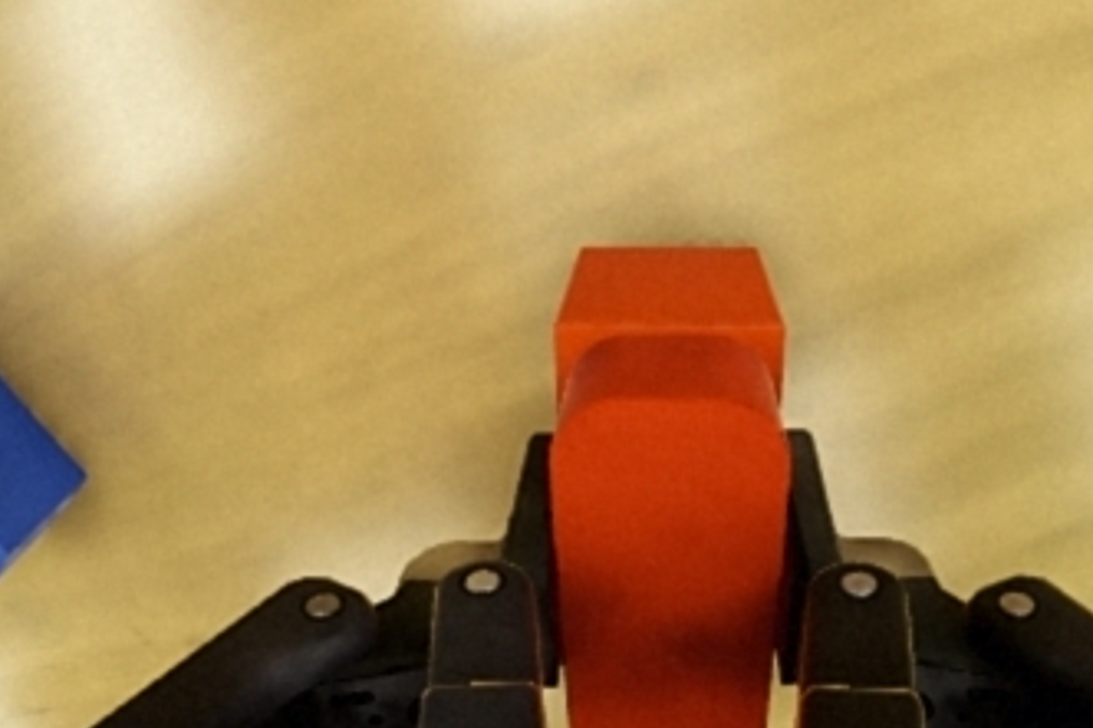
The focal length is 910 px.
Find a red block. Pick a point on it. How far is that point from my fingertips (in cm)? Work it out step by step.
Where the fingertips would meet: pixel (667, 489), depth ~ 14.8 cm
Red block: pixel (656, 607), depth ~ 11.1 cm
Forward = object depth - fingertip depth = 11.1 - 14.8 = -3.7 cm
Right of the fingertips ~ -0.2 cm
Down from the fingertips ~ 0.7 cm
Straight-line distance = sqrt(forward**2 + right**2 + down**2) = sqrt((-3.7)**2 + (-0.2)**2 + 0.7**2) = 3.8 cm
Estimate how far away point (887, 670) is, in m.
0.087
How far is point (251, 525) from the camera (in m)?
0.198
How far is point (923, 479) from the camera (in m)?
0.191
